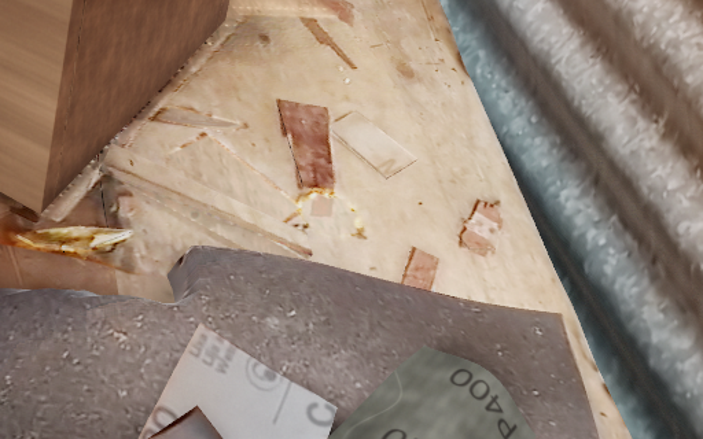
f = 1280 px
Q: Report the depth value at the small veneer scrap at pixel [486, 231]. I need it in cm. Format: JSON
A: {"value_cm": 66.6}
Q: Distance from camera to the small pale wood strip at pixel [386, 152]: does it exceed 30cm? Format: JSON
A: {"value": true}
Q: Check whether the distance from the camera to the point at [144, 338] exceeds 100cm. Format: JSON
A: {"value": false}
